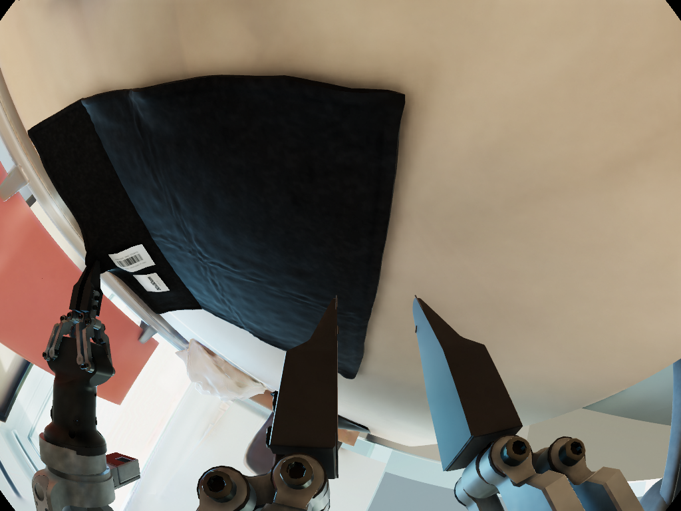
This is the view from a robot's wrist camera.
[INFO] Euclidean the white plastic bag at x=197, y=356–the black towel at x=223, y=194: 822 millimetres
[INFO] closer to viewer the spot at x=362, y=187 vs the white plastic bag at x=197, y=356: the spot at x=362, y=187
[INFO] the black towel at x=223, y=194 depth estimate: 147 millimetres
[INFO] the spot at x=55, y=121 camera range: 130 millimetres
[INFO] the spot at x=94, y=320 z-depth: 199 millimetres
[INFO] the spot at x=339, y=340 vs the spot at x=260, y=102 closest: the spot at x=260, y=102
